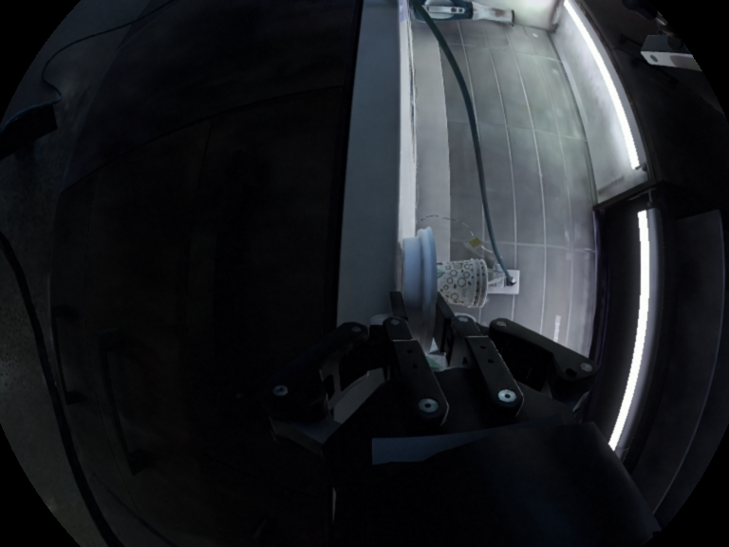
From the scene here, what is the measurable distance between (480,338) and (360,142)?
15.7 cm

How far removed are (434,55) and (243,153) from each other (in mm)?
980

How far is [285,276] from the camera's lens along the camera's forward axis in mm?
193

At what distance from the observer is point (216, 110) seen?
0.220 meters

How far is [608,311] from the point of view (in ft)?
1.934

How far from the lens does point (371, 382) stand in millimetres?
178

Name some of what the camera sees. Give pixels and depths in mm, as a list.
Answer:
- dark kitchen cabinet (81,392): 291 mm
- dark cable (427,17): 201 mm

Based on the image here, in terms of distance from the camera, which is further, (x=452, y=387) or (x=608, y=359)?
(x=608, y=359)

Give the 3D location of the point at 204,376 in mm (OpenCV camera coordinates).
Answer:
(-147, 95, 208)

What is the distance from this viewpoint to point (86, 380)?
0.280m

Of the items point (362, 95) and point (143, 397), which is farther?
point (143, 397)

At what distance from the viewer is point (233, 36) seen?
0.228 m

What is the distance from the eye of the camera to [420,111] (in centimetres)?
76.0

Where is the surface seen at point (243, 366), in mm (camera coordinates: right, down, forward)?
(-99, 76, 199)

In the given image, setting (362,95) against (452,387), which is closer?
(452,387)

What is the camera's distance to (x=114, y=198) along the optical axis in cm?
25.8

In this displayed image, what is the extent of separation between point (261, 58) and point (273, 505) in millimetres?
466

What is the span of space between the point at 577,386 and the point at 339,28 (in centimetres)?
33.4
